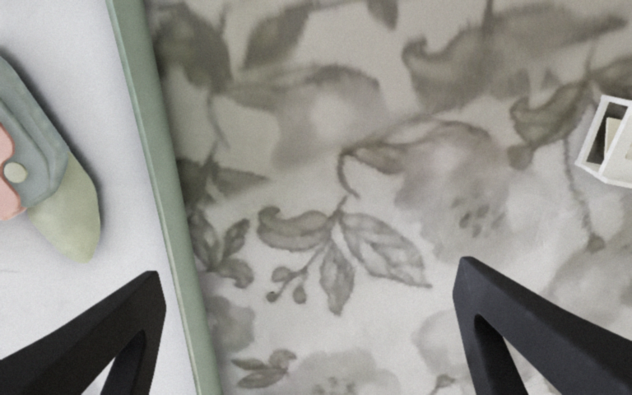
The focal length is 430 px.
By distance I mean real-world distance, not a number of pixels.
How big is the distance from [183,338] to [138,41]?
0.460 feet

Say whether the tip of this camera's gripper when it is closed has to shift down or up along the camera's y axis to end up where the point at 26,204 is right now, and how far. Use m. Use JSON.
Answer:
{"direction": "up", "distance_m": 0.019}

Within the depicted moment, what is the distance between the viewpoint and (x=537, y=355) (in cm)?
7.6

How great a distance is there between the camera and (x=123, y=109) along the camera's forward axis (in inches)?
7.22

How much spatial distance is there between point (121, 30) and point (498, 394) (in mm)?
156

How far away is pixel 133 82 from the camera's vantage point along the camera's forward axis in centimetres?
15.3

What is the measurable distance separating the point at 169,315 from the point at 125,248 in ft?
0.130

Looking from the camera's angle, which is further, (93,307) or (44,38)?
(44,38)

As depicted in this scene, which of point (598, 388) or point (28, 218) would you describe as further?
point (28, 218)

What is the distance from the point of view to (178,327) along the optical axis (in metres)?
0.214

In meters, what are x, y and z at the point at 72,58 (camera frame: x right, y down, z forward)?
(-0.100, -0.057, 0.177)

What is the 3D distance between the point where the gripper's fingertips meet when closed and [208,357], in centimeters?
12.2

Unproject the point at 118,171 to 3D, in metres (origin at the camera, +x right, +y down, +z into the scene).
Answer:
(-0.087, -0.012, 0.191)

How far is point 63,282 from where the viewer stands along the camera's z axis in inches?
8.13

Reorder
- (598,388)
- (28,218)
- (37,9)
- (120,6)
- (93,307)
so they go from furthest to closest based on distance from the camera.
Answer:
(28,218), (37,9), (120,6), (93,307), (598,388)

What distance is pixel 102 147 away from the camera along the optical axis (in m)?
0.188

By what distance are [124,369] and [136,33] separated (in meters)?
0.121

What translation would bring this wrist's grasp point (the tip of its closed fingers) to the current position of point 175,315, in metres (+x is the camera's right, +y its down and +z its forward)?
(-0.067, 0.036, 0.098)

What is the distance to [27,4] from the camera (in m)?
0.171

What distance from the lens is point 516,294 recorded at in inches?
3.37

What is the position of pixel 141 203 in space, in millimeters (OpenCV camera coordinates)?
(-79, 3, 196)

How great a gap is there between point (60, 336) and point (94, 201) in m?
0.124

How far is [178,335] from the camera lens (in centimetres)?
21.5

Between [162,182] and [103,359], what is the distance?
0.097m

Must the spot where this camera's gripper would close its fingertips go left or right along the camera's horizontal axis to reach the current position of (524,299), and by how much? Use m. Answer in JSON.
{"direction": "right", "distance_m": 0.042}

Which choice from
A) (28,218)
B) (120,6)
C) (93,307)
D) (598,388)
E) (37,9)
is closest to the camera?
(598,388)

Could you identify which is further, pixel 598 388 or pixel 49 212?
pixel 49 212
